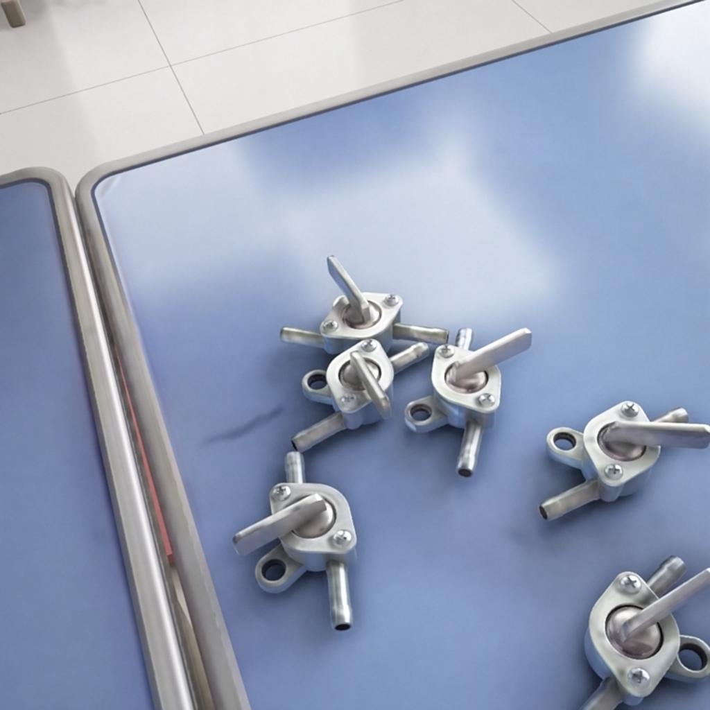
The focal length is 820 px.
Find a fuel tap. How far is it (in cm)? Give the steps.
Position in the image: (360, 401)
Endpoints: (343, 352), (370, 423)
Span in pixels = sqrt((370 - 343)^2 + (423 - 352)^2) = 76 px
Actual span: about 2.4 cm
Distance from the camera = focal length * actual span / span in pixels = 820 * 2.4 / 76 = 25.9 cm
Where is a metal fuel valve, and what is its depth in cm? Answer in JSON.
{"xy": [622, 638], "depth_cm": 19.5}
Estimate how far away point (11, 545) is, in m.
0.239
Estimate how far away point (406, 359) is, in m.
0.271
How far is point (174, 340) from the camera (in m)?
0.295
